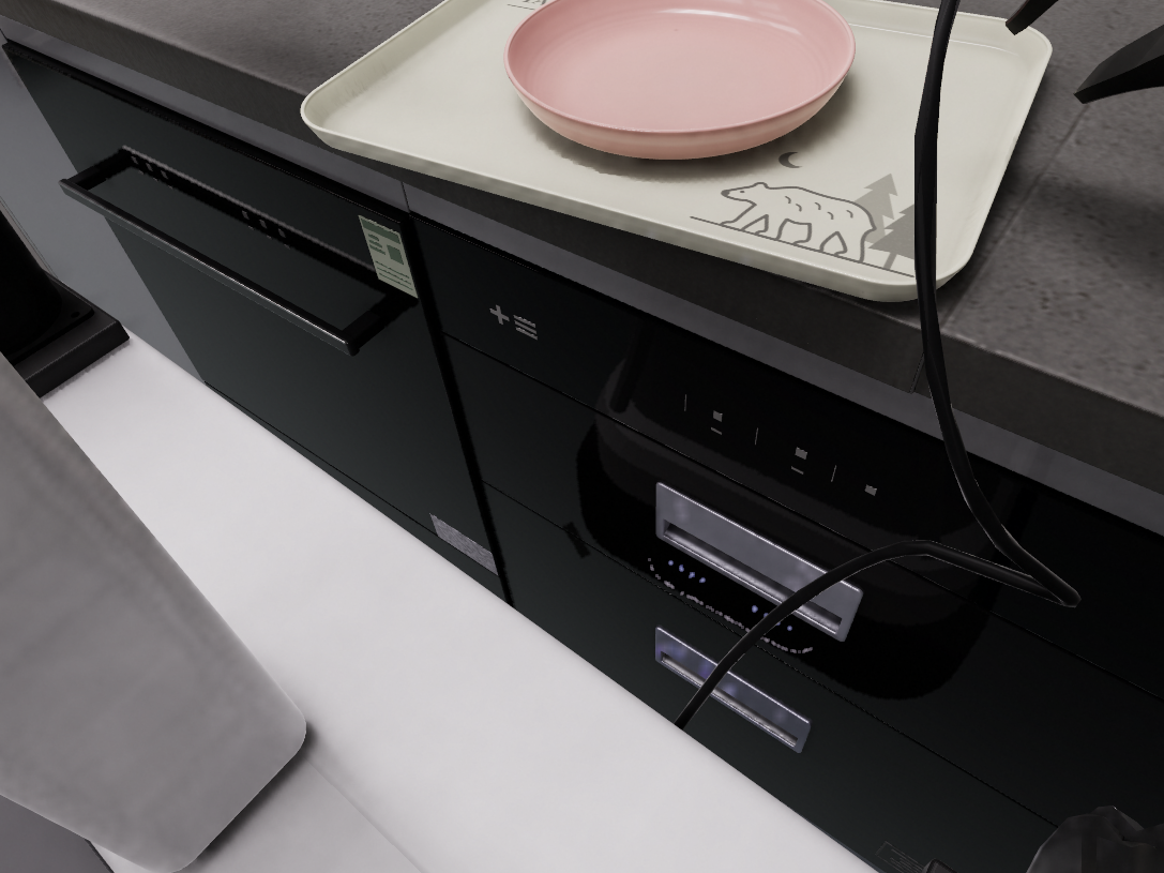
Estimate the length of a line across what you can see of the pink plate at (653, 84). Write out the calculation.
Actual size ≈ 19.7 cm
Opposite edges: (504, 65), (851, 65)
Size in the image = 851 - 504 = 347 px
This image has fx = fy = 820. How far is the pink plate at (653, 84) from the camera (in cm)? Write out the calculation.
Distance from the camera = focal length * actual size / size in the image = 820 * 19.7 / 347 = 46.6 cm
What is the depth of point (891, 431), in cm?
43.2
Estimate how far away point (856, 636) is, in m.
0.583
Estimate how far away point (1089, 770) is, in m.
0.517
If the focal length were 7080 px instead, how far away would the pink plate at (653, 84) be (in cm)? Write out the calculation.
Distance from the camera = focal length * actual size / size in the image = 7080 * 19.7 / 347 = 401.9 cm
